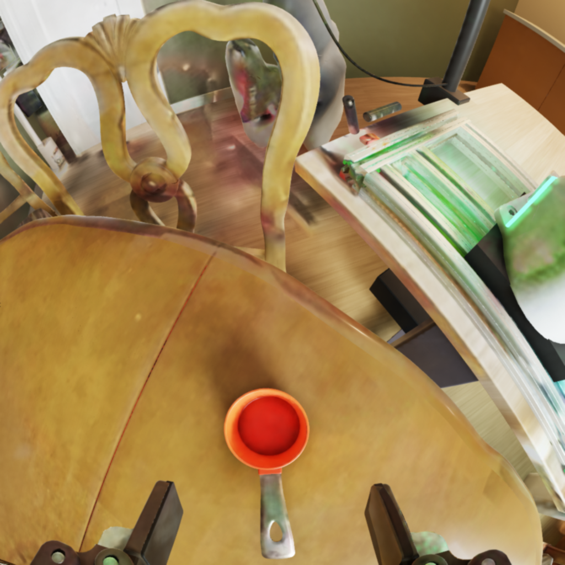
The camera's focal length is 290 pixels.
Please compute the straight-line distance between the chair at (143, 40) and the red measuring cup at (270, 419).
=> Looks like 390 mm.
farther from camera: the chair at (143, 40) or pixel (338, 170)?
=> pixel (338, 170)
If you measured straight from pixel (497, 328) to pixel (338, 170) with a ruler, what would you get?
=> My estimate is 254 mm.
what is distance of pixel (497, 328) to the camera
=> About 226 mm.
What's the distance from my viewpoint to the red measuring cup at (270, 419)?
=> Around 200 mm.
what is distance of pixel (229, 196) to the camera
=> Pixel (229, 196) sits about 1252 mm away.
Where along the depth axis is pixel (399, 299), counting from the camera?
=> Approximately 805 mm.
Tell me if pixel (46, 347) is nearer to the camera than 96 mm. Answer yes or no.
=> no
